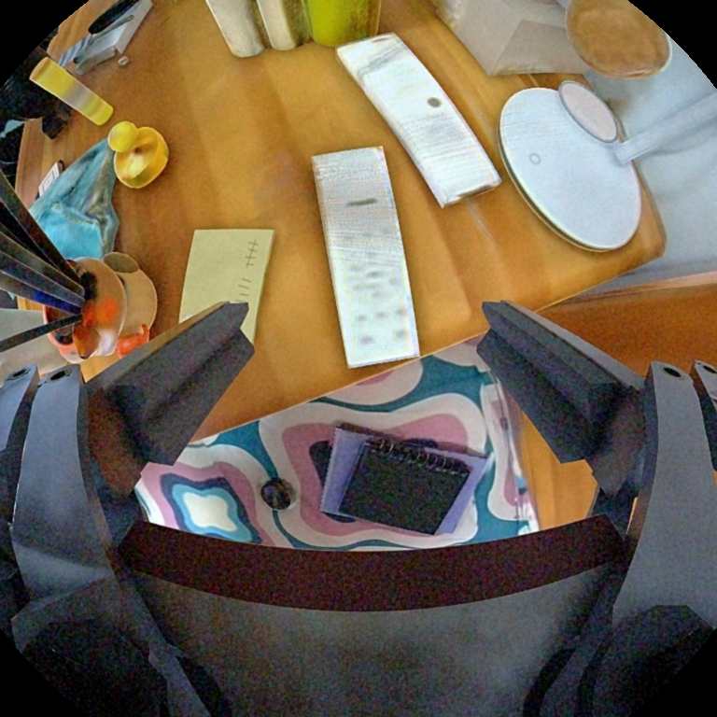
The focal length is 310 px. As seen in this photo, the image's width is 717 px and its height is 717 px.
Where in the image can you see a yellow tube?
[105, 118]

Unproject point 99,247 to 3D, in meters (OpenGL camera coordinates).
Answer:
(-0.199, 0.085, -0.167)

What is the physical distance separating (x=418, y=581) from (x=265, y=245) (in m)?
0.191

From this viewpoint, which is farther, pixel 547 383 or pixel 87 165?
pixel 87 165

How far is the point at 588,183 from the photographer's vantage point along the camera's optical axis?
0.160 metres

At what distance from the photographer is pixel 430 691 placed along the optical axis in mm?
10

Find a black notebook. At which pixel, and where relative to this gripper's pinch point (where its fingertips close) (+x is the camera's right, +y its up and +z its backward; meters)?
[409, 488], offset (0.067, -0.196, -0.273)

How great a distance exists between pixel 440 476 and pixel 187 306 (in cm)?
36.0

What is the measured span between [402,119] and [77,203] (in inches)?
10.28

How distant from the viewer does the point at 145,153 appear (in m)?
0.145

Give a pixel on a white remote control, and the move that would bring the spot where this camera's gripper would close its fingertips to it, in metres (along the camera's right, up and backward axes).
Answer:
(374, 256), offset (0.007, 0.041, -0.050)

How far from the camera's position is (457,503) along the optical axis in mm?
405

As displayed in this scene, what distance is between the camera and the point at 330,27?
0.136m

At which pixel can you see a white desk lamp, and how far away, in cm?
(533, 123), 15.5 cm

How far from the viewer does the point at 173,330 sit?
73mm

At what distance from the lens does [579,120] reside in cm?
15.0

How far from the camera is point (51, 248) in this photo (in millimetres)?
78

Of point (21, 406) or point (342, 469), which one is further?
point (342, 469)

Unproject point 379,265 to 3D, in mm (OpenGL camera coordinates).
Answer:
(12, 53, -171)

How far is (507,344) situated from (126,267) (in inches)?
8.59

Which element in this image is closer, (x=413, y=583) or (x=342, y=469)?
(x=413, y=583)
